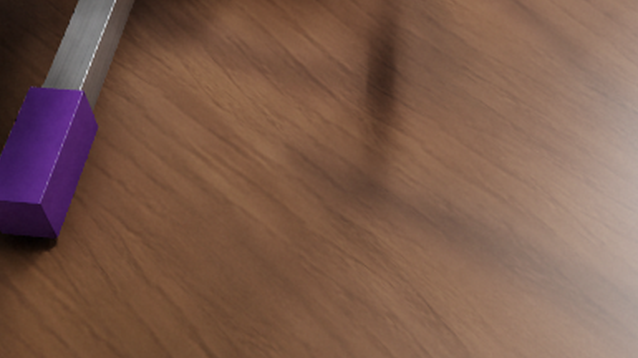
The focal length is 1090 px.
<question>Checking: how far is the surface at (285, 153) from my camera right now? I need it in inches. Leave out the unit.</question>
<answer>10.4</answer>
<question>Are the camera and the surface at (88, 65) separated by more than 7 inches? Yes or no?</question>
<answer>yes</answer>
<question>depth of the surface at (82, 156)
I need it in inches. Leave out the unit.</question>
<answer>10.4</answer>
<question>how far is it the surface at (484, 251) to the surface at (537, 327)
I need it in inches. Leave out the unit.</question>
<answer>0.9</answer>
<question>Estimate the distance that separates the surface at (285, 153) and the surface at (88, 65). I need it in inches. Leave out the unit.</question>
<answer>2.1</answer>
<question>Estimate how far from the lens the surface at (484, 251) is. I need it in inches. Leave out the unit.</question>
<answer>9.6</answer>
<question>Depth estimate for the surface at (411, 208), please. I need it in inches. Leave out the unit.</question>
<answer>9.9</answer>
